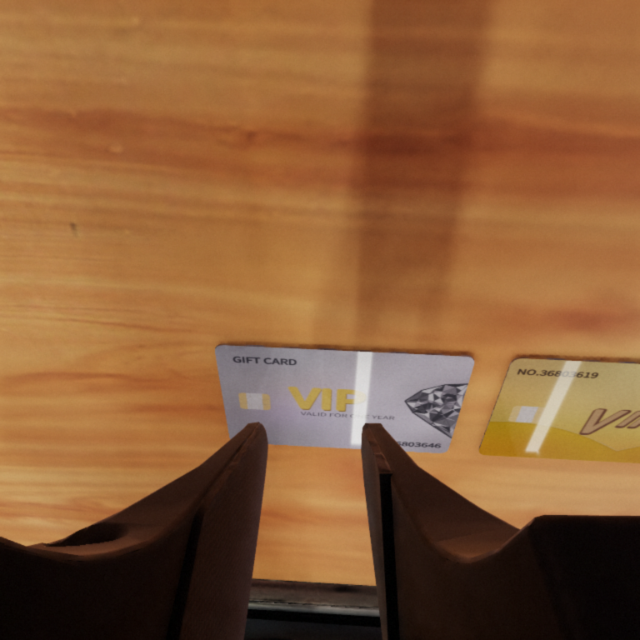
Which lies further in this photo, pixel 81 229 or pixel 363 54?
pixel 81 229

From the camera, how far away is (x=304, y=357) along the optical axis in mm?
172

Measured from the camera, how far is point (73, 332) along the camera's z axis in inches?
6.81

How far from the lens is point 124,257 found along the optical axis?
15.2cm

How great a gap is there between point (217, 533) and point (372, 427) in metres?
0.056

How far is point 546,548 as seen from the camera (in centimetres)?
3.2

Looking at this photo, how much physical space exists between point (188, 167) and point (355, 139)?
0.140ft

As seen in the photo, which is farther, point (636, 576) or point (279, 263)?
point (279, 263)

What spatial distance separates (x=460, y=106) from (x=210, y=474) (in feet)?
0.316

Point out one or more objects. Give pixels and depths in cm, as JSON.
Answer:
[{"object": "yellow card", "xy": [587, 392], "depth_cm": 17.6}, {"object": "silver card", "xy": [395, 392], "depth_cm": 18.2}]

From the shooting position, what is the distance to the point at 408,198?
13.4 centimetres

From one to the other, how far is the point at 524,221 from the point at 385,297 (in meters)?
0.044

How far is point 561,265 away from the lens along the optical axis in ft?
0.477

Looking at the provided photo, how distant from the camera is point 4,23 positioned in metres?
0.112

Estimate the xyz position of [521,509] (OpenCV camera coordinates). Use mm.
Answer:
(90, 84, 232)

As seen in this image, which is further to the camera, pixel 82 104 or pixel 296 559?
pixel 296 559

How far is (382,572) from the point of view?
0.109 m

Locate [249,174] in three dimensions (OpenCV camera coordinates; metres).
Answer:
(-0.018, -0.037, 0.132)
